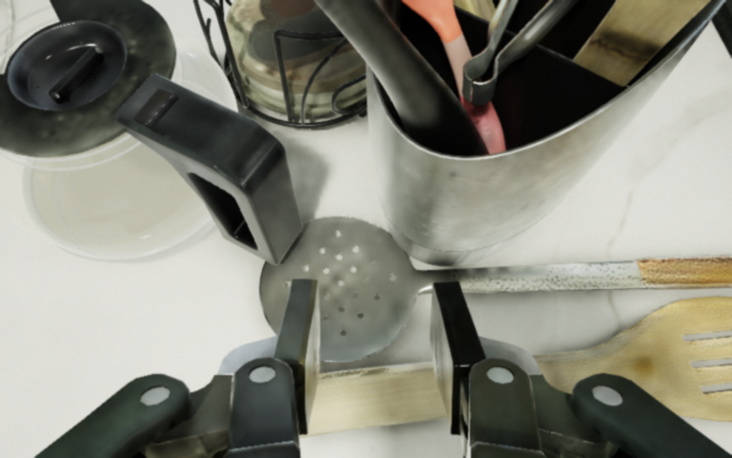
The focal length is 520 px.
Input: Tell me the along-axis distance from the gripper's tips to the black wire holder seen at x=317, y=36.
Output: About 6 in
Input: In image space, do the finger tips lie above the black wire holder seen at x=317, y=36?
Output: No
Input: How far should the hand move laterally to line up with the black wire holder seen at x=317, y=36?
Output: Left: 1 in
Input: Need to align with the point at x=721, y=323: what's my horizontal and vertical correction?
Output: Right: 7 in and down: 3 in
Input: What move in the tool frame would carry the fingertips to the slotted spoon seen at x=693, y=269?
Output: Right: 7 in, down: 2 in and forward: 5 in
